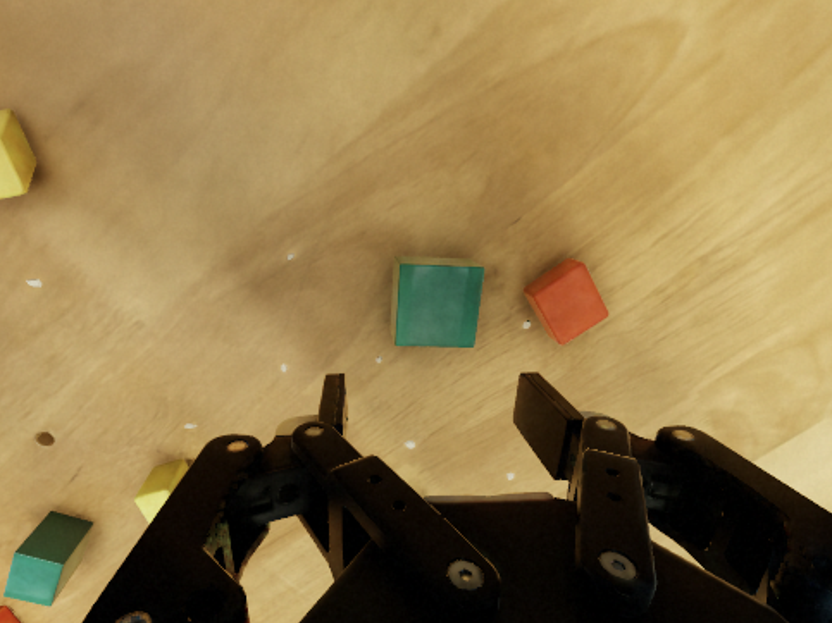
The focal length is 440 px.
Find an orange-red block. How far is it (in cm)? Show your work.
Location: (565, 307)
Opposite edges: (549, 270), (585, 332)
Apparent span = √((585 − 549)² + (332 − 270)²) = 72 px
Actual span ≈ 3.6 cm
Depth = focal length × actual span ÷ apparent span = 440 × 3.6 ÷ 72 = 22.0 cm
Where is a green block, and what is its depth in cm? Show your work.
Location: (443, 312)
Opposite edges: (391, 300), (480, 304)
Apparent span = √((480 − 391)² + (304 − 300)²) = 89 px
Actual span ≈ 4.1 cm
Depth = focal length × actual span ÷ apparent span = 440 × 4.1 ÷ 89 = 20.3 cm
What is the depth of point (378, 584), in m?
0.074
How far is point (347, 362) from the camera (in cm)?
23.5
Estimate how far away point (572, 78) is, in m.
0.192
